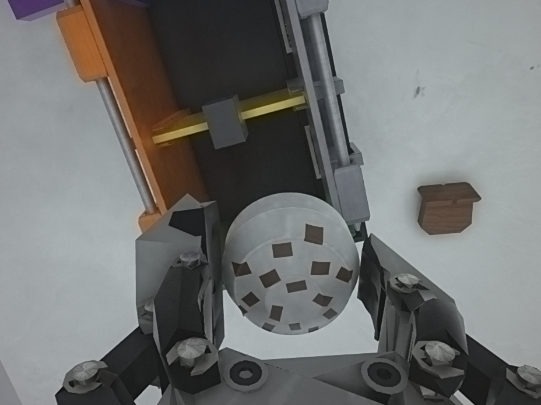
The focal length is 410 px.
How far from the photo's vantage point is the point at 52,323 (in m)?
0.38

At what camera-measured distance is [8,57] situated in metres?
0.30

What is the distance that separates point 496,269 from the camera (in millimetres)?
350

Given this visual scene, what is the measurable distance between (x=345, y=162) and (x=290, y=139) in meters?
0.08

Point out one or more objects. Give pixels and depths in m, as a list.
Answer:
- grey block (231, 124): 0.200 m
- white ball (294, 277): 0.123 m
- rod (337, 130): 0.202 m
- brown wooden block (449, 212): 0.318 m

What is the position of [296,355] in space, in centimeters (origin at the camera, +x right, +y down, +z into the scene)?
(2.4, 14.4, 38.7)

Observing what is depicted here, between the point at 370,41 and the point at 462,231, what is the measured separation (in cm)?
16.4

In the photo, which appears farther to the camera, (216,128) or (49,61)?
(49,61)

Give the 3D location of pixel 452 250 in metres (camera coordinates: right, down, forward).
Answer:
(0.152, 0.040, 0.345)

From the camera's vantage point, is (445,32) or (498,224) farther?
(498,224)

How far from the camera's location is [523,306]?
1.187 feet

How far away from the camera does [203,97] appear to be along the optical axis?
0.28 metres

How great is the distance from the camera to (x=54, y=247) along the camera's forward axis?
35.3 cm

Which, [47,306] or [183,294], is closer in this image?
[183,294]

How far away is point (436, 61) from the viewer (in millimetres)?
293

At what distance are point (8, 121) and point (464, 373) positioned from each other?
353mm

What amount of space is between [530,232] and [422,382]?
323 mm

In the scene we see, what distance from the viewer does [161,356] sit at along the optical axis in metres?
0.07
